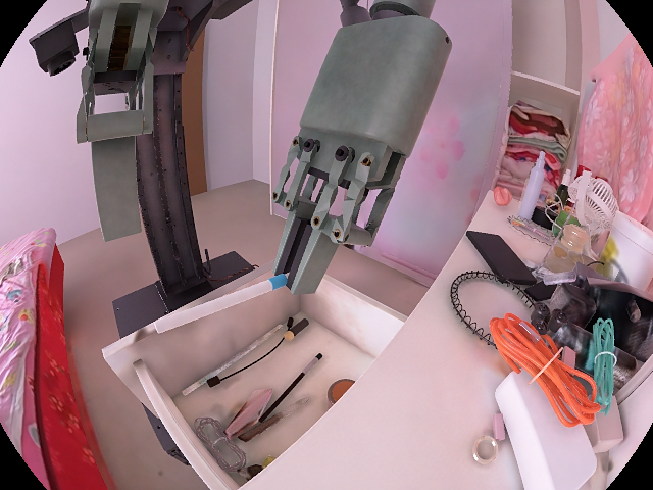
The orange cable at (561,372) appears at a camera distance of 115 millimetres.
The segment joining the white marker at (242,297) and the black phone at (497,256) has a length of 340 millimetres.
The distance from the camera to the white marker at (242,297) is 167 millimetres.
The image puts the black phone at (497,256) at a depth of 315 millimetres.
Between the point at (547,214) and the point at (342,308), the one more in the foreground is the point at (342,308).
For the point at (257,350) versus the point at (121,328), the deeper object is the point at (121,328).
